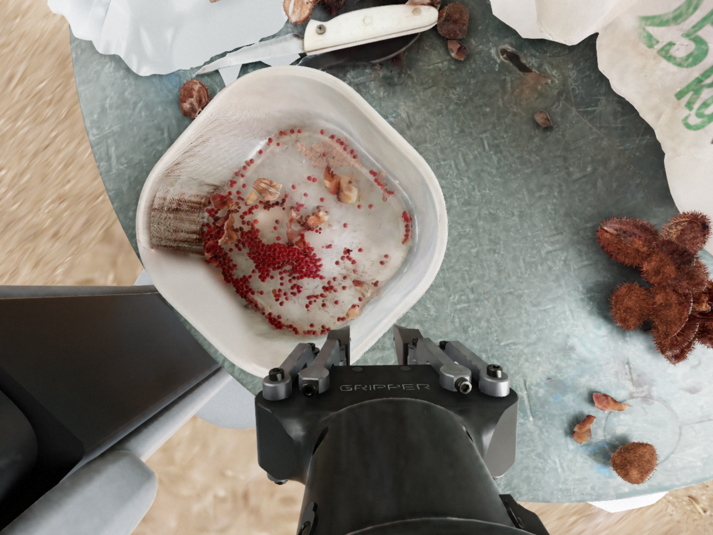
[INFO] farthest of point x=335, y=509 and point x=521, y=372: point x=521, y=372
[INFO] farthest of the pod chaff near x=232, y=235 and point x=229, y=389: point x=229, y=389
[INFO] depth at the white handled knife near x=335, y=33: 0.296 m
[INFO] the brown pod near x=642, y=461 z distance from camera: 0.303 m
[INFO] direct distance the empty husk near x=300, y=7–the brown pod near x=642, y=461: 0.523 m
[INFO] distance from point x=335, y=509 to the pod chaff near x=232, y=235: 0.294 m
